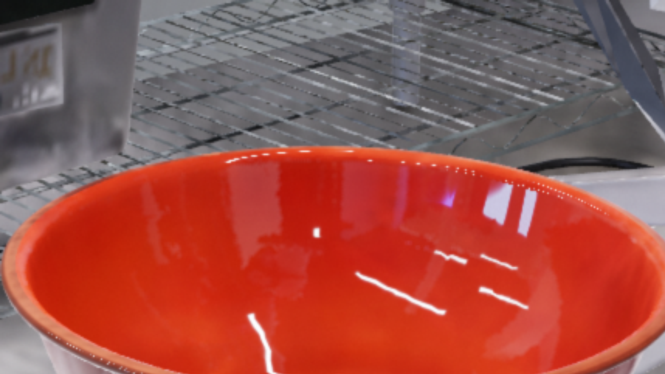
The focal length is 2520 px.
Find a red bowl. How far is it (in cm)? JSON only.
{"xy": [237, 308], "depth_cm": 64.9}
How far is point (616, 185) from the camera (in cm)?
177.3
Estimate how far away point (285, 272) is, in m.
0.656
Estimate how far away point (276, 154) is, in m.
0.655
